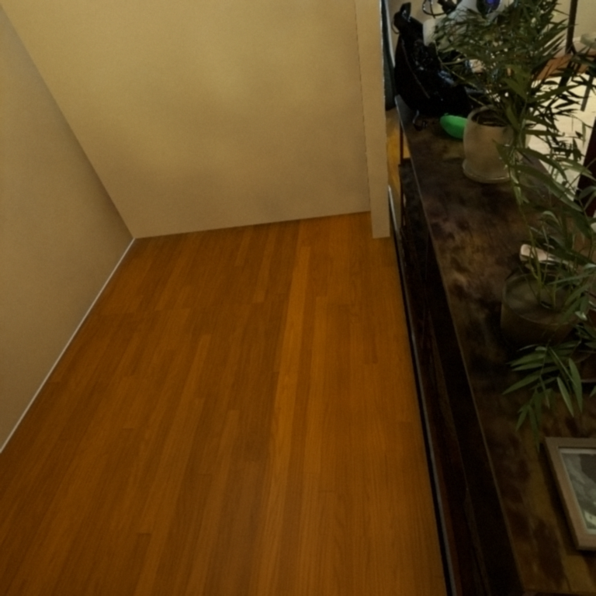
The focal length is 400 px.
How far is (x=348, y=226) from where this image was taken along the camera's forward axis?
2.468 m

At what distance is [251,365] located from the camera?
5.998ft

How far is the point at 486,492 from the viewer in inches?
33.07

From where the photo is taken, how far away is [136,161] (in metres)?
2.429

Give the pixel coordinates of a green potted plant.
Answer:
[496, 128]

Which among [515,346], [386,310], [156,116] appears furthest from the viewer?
[156,116]

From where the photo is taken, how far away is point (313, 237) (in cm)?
245.0

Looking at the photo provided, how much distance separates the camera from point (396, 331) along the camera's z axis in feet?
5.927

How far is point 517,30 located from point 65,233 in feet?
7.266

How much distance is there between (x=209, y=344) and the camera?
1.970 meters

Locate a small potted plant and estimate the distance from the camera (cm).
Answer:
(531, 296), 70.3 cm

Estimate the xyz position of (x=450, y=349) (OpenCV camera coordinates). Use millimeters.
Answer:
(422, 143, 1117)

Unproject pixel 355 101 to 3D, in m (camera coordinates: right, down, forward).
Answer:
(0.300, -1.021, 2.093)

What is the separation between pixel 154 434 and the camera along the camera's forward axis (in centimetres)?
166.0

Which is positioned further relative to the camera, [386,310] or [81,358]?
[81,358]

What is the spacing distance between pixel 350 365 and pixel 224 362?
582mm

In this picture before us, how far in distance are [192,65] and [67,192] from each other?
979mm

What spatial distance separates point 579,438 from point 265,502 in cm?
107.1

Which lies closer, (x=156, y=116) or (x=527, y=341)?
(x=527, y=341)
